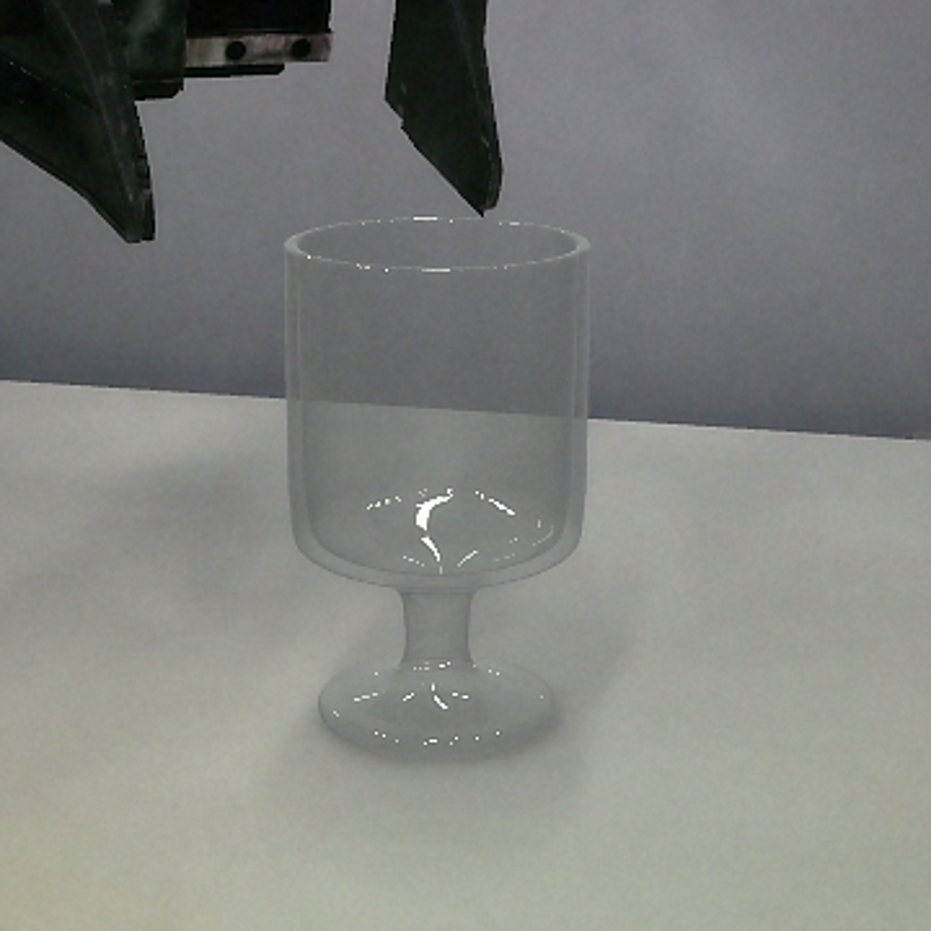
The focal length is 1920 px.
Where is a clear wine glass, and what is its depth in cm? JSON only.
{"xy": [451, 314], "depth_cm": 39.7}
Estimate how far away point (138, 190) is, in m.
0.47
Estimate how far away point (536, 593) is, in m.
0.54
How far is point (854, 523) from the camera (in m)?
0.60
